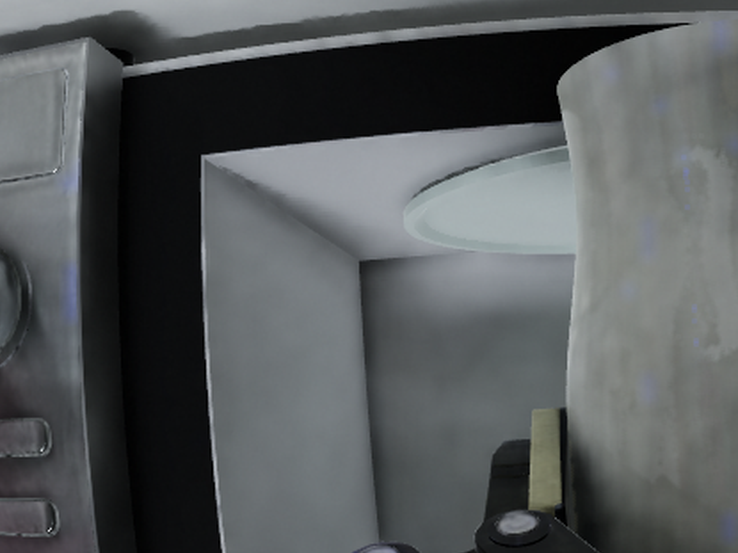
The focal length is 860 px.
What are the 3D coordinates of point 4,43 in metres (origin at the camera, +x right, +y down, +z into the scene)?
(-0.129, -0.079, 0.278)

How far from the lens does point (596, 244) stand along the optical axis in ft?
0.445

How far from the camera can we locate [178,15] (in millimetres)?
270

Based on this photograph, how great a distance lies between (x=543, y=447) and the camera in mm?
135

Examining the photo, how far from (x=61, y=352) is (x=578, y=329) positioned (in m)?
0.151

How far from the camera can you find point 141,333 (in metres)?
0.250

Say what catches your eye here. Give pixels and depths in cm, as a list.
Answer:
- round plate (546, 216): 34.7 cm

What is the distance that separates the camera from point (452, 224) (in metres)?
0.358

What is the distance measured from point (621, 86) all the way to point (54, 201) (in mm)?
167

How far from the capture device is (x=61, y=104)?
0.778 feet

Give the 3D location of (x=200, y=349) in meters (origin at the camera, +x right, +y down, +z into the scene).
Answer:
(-0.049, 0.020, 0.246)

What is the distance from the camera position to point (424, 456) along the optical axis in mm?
456

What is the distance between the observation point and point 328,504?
1.181ft
